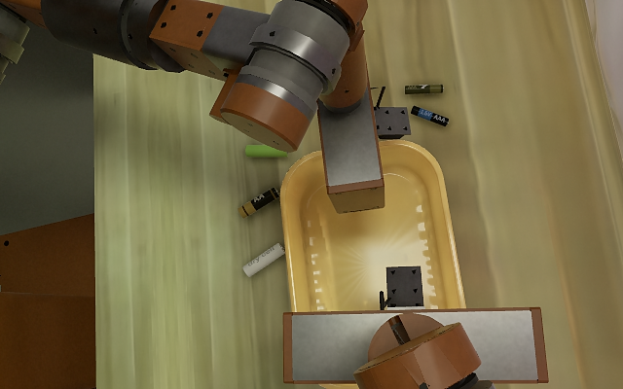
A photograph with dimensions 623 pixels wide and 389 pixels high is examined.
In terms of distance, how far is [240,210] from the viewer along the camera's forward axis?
63.1 centimetres

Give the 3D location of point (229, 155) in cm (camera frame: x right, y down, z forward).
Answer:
(-10.0, -4.8, 66.2)

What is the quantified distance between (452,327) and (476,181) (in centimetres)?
44.1

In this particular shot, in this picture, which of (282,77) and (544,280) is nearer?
(282,77)

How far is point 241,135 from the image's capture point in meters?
0.67

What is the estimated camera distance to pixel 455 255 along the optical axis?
21.25 inches

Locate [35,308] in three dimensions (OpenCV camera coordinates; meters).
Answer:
(-0.360, 0.149, 0.710)

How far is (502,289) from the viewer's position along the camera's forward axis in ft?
1.92

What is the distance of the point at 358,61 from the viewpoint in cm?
34.8

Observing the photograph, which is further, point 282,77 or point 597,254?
point 597,254

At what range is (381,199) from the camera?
454mm

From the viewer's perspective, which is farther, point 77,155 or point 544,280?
point 77,155

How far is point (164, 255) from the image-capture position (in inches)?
25.44

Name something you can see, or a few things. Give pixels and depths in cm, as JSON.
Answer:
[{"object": "small dark battery", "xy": [434, 88], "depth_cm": 63.3}, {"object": "white battery", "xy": [259, 264], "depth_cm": 61.5}]

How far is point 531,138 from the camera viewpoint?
2.020 feet

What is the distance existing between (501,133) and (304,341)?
0.39 m

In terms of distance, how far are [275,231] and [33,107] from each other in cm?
123.9

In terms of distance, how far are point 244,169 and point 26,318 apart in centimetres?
33.8
